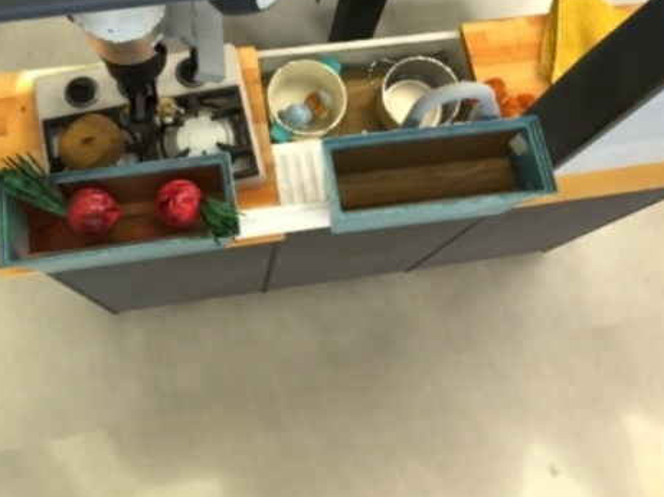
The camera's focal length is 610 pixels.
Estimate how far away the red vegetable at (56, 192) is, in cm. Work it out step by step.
Real span ~ 12.7 cm
Edges: (8, 166), (112, 223)
Span in the image = sqrt((112 - 8)**2 + (223 - 166)**2) = 119 px
Distance = focal length * real span / span in the image = 610 * 12.7 / 119 = 65.1 cm
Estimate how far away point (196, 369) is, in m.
1.354
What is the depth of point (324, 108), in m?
0.955
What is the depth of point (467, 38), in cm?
95.0
